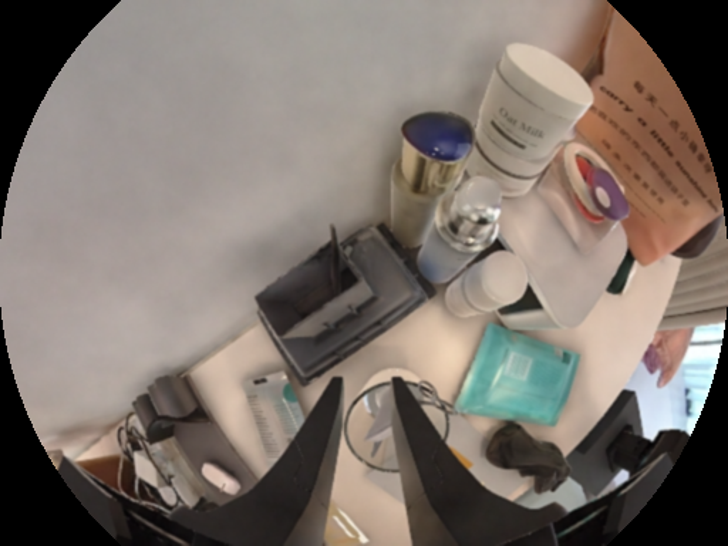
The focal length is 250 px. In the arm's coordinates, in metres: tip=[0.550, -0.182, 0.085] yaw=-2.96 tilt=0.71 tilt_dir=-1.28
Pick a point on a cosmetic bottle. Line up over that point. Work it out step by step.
Cosmetic bottle: at (464, 238)
Where the gripper would land: (379, 349)
Error right in the picture ≈ 0.059 m
Error up in the picture ≈ 0.079 m
Picture right, in the arm's axes = (cos(yaw), sin(yaw)) = (cos(-2.96), sin(-2.96)) = (-0.984, -0.181)
Picture up, in the arm's axes = (-sin(yaw), cos(yaw)) = (0.181, -0.984)
Move = error right * picture right + error up * picture up = 0.059 * (-0.984, -0.181) + 0.079 * (0.181, -0.984) = (-0.044, -0.088) m
New position = tip + move = (0.550, -0.182) + (-0.044, -0.088) = (0.506, -0.270) m
Distance to move = sqrt((-0.044)^2 + (-0.088)^2) = 0.098 m
Lined up before the move (within 0.02 m)? 0.098 >= 0.02, so no
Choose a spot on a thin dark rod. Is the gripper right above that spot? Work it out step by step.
Thin dark rod: at (333, 245)
Where the gripper would land: (379, 349)
Error right in the picture ≈ -0.021 m
Error up in the picture ≈ 0.070 m
Picture right, in the arm's axes = (cos(yaw), sin(yaw)) = (cos(-2.96), sin(-2.96)) = (-0.984, -0.181)
Picture up, in the arm's axes = (-sin(yaw), cos(yaw)) = (0.181, -0.984)
Move = error right * picture right + error up * picture up = -0.021 * (-0.984, -0.181) + 0.070 * (0.181, -0.984) = (0.033, -0.065) m
New position = tip + move = (0.550, -0.182) + (0.033, -0.065) = (0.583, -0.247) m
Distance to move = sqrt(0.033^2 + (-0.065)^2) = 0.073 m
Lined up (within 0.02 m)? 0.073 >= 0.02, so no
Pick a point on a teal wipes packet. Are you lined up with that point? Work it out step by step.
Teal wipes packet: at (541, 377)
Where the gripper would land: (379, 349)
Error right in the picture ≈ 0.188 m
Error up in the picture ≈ -0.046 m
Picture right, in the arm's axes = (cos(yaw), sin(yaw)) = (cos(-2.96), sin(-2.96)) = (-0.984, -0.181)
Picture up, in the arm's axes = (-sin(yaw), cos(yaw)) = (0.181, -0.984)
Move = error right * picture right + error up * picture up = 0.188 * (-0.984, -0.181) + (-0.046) * (0.181, -0.984) = (-0.193, 0.011) m
New position = tip + move = (0.550, -0.182) + (-0.193, 0.011) = (0.357, -0.171) m
Distance to move = sqrt((-0.193)^2 + 0.011^2) = 0.193 m
Lined up (within 0.02 m)? 0.193 >= 0.02, so no
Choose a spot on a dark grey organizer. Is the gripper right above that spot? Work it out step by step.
Dark grey organizer: at (327, 332)
Where the gripper would land: (379, 349)
Error right in the picture ≈ -0.043 m
Error up in the picture ≈ 0.020 m
Picture right, in the arm's axes = (cos(yaw), sin(yaw)) = (cos(-2.96), sin(-2.96)) = (-0.984, -0.181)
Picture up, in the arm's axes = (-sin(yaw), cos(yaw)) = (0.181, -0.984)
Move = error right * picture right + error up * picture up = -0.043 * (-0.984, -0.181) + 0.020 * (0.181, -0.984) = (0.046, -0.012) m
New position = tip + move = (0.550, -0.182) + (0.046, -0.012) = (0.596, -0.194) m
Distance to move = sqrt(0.046^2 + (-0.012)^2) = 0.048 m
Lined up (within 0.02 m)? 0.048 >= 0.02, so no
